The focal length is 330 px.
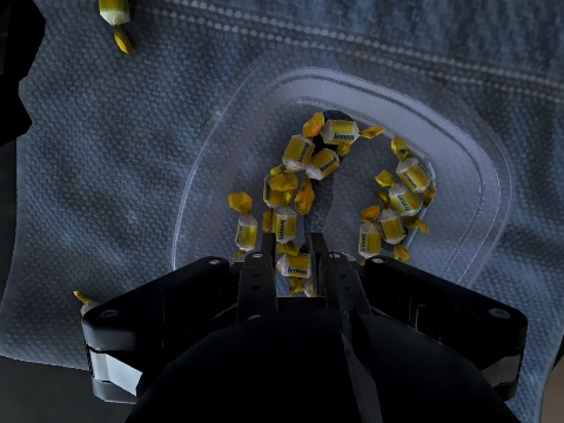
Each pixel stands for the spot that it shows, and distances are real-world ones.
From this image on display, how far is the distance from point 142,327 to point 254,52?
180 mm

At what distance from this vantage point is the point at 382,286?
0.134 metres

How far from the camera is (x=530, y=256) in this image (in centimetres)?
24.4

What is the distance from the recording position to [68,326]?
9.74 inches

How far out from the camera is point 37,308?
0.241 meters

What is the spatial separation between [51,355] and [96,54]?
21.7 centimetres

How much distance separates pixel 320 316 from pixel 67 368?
311mm

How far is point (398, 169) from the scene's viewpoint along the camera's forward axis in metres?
0.216

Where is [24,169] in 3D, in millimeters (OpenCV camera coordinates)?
(-179, -29, 228)

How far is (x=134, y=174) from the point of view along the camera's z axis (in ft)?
0.746

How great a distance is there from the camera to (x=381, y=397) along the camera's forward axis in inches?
1.42

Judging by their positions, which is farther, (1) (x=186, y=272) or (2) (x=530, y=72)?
(2) (x=530, y=72)

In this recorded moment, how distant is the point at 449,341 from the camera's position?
97 millimetres

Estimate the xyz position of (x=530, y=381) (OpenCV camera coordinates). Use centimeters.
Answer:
(20.0, 13.6, 26.8)

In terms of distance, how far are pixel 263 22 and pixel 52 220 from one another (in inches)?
7.82

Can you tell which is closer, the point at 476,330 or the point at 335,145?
the point at 476,330
